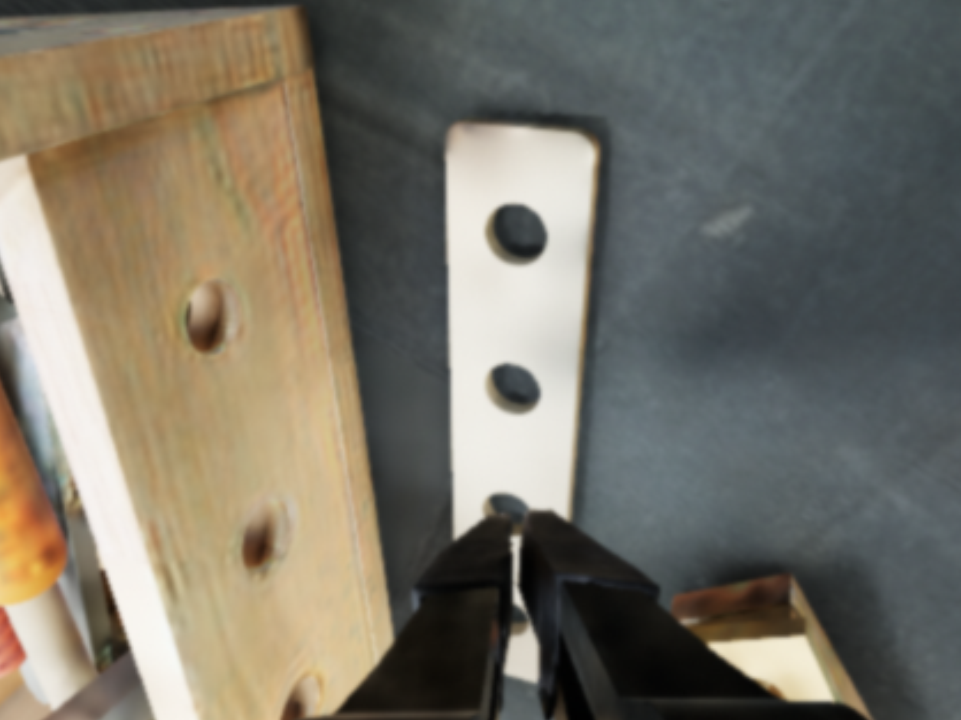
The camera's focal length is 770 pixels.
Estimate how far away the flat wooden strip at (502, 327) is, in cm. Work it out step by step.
Actual size ≈ 3.1 cm
Endpoints: (448, 327), (586, 327)
Apparent size = 586 − 448 = 138 px
Distance = focal length × actual size ÷ apparent size = 770 × 3.1 ÷ 138 = 17.3 cm
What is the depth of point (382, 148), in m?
0.16
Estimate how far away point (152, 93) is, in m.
0.12
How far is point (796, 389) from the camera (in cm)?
15.5
